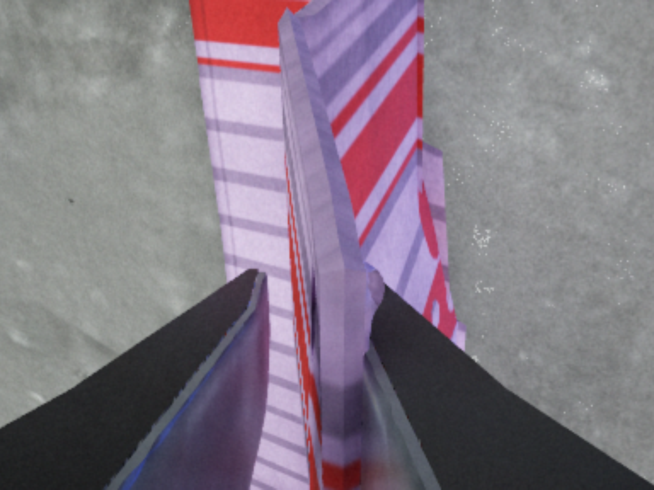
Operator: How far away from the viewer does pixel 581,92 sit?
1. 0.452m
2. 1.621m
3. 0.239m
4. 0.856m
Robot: 3. 0.239m
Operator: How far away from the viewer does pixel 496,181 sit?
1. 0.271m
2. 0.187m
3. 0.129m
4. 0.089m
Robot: 1. 0.271m
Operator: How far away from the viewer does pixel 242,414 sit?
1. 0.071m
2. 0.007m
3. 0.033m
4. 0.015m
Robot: 1. 0.071m
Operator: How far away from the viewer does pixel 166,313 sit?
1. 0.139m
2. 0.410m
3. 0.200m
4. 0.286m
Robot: 2. 0.410m
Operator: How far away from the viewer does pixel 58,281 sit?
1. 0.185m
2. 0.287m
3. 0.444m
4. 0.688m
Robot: 3. 0.444m
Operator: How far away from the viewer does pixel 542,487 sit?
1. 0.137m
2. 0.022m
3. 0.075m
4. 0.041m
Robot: 4. 0.041m
